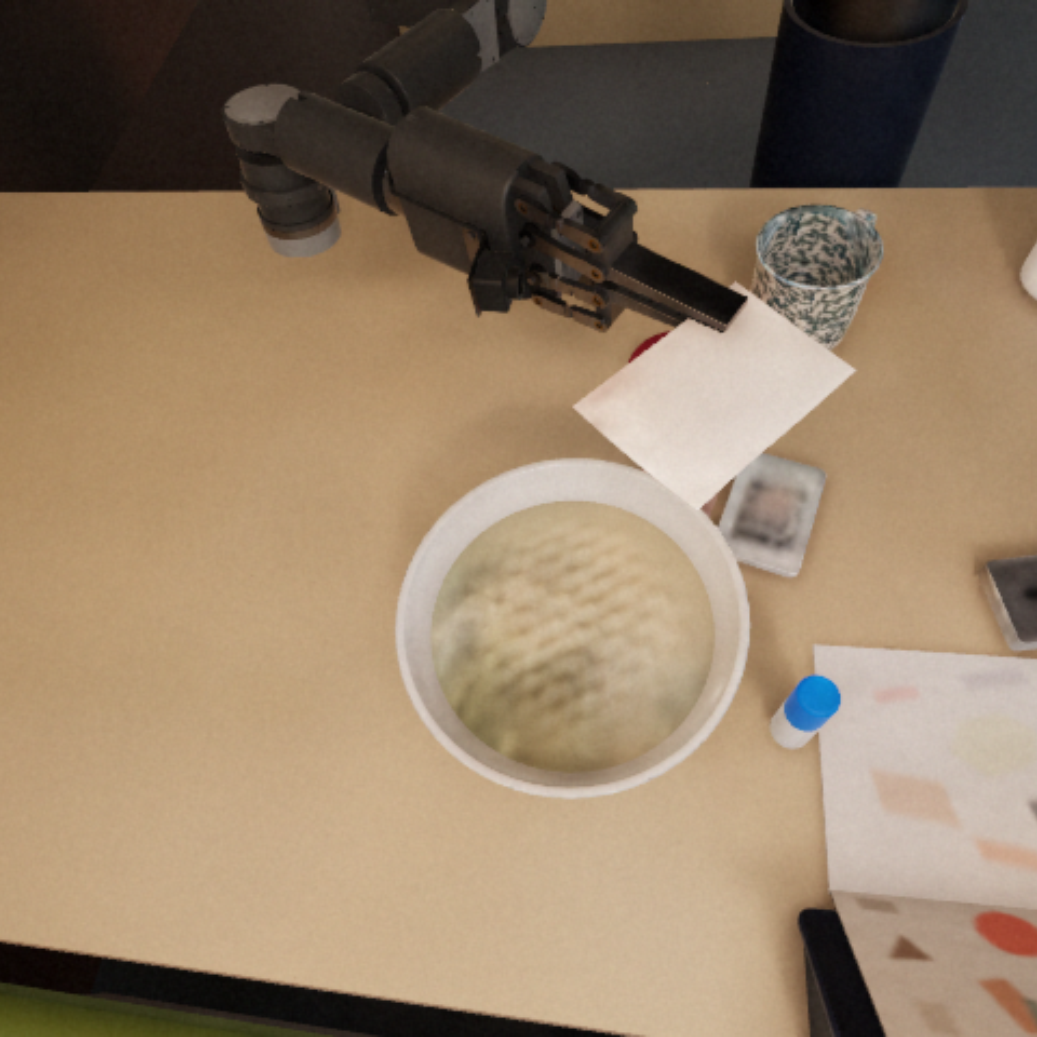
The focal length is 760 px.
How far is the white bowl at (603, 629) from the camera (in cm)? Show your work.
Actual size ≈ 20.3 cm
Opposite edges: (451, 507), (693, 749)
Apparent size = √((693 − 451)² + (749 − 507)²) = 342 px
Distance from the camera = focal length × actual size / apparent size = 760 × 20.3 / 342 = 45.1 cm
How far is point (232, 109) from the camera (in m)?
0.494
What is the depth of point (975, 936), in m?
0.402
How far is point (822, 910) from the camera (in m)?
0.431
